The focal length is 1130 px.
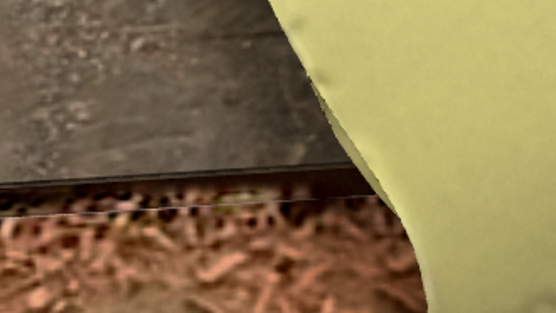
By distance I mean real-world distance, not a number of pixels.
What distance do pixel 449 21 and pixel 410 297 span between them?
0.076 metres

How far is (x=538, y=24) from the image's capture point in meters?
0.285

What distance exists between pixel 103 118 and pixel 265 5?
0.183ft

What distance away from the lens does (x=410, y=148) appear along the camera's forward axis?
0.911 ft

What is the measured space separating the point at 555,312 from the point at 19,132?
151mm

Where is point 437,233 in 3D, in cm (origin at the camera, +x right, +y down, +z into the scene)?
(3.8, 1.8, 27.7)

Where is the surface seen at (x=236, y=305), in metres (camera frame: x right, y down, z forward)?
(-0.011, 0.041, 0.308)

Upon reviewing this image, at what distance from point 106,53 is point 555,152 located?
0.125m

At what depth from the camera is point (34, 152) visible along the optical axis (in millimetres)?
314

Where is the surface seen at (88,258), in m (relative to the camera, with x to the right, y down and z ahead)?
(-0.053, 0.028, 0.311)

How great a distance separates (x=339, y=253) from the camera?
31.0 centimetres

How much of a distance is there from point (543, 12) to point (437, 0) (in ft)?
0.087

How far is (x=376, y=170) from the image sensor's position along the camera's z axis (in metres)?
0.276

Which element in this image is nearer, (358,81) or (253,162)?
(358,81)

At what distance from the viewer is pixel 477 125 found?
0.280 m

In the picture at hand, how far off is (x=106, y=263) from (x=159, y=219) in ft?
0.062

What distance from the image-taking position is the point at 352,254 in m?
0.310

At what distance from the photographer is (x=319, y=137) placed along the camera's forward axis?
315 millimetres

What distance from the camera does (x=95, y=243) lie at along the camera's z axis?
31.2cm

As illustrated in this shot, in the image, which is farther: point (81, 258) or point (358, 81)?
point (81, 258)

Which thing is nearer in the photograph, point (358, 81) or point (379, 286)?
point (358, 81)
